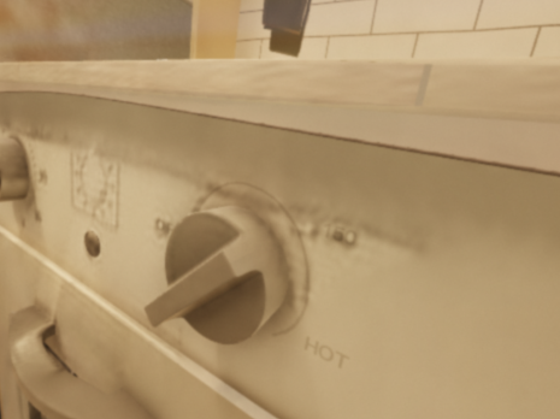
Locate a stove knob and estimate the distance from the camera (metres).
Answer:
(223, 263), 0.060 metres

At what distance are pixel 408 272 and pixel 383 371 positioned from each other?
28mm

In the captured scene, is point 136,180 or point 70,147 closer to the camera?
point 136,180

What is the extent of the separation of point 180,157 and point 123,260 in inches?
2.47

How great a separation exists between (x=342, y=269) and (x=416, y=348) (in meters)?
0.025

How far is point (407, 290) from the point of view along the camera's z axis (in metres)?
0.063

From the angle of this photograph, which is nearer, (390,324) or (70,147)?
(390,324)

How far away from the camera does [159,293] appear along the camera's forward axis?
11.2cm

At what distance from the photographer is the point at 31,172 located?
0.156 meters

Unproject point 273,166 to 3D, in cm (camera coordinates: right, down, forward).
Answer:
(-0.2, -1.3, 7.5)

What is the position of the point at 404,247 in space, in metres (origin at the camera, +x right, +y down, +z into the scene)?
(0.029, 0.009, 0.062)

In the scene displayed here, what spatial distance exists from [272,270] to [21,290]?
0.213 meters

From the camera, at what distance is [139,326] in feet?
0.397

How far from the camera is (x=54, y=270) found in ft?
0.500

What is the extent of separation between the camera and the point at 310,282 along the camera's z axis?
7.6cm

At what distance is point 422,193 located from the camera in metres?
0.058

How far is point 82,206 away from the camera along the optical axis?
0.133 m

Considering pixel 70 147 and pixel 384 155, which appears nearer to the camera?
pixel 384 155
